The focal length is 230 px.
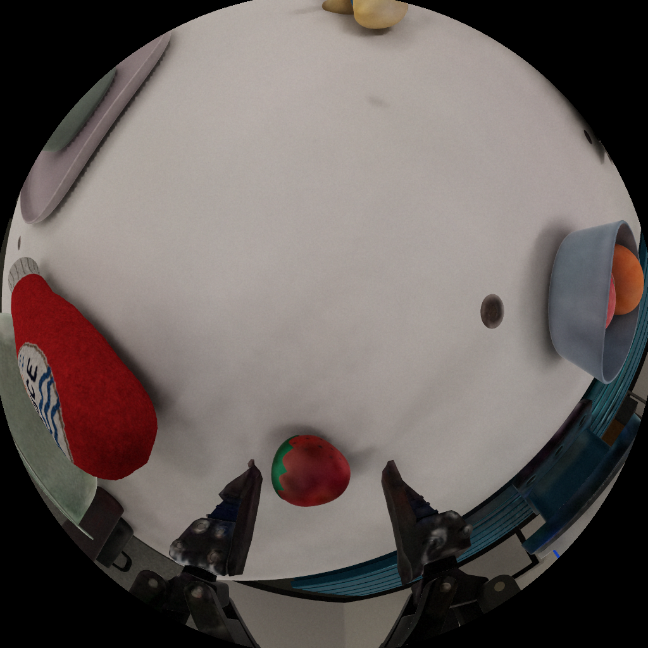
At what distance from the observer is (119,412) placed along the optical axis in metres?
0.07

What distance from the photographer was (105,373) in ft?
0.26

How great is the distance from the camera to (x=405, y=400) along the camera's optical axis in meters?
0.12

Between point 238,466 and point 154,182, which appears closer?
point 154,182

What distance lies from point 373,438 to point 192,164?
193 millimetres

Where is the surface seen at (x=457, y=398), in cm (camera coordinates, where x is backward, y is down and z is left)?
(-12.1, 4.7, -8.3)

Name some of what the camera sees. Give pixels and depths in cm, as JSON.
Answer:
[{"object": "plush ketchup bottle", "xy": [108, 404], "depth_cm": 7.0}, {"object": "red green toy", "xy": [296, 464], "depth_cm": 9.4}, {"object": "blue-grey bowl", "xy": [575, 307], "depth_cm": 7.6}]

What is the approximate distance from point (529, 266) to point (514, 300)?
0.03 metres

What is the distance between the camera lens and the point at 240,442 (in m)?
0.13

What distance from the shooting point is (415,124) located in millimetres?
85

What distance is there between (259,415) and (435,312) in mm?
113

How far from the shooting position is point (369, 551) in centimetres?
17.4

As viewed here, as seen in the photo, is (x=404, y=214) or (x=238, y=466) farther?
(x=238, y=466)

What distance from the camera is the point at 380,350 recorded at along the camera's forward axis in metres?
0.11

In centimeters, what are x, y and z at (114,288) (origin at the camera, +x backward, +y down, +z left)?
(-10.6, -2.4, 13.9)

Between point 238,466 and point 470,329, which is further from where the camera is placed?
point 238,466

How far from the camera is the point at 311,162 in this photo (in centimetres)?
9.2

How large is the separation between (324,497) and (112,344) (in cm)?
17.0
